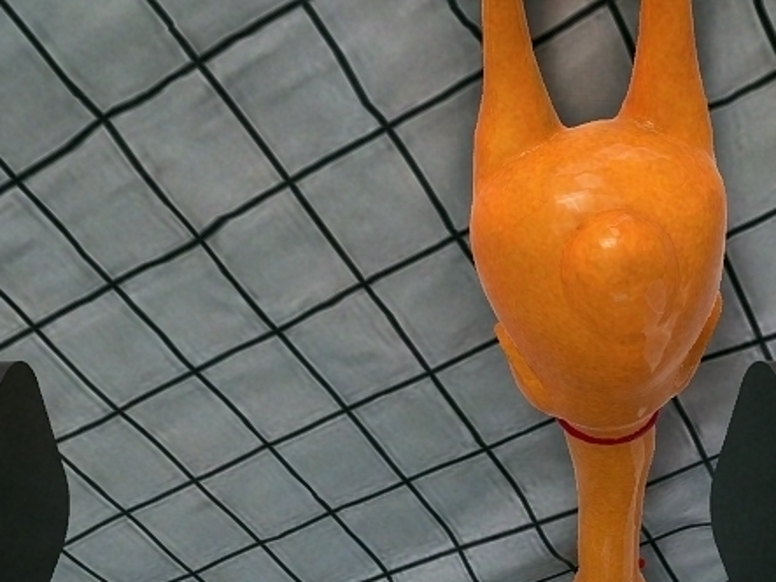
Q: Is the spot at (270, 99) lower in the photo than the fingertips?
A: No.
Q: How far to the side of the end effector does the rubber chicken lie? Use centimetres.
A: 5.7 centimetres to the right, approximately.
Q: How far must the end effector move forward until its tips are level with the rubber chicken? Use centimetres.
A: Approximately 14.8 centimetres.
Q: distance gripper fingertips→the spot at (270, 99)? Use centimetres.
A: The gap is 22.5 centimetres.
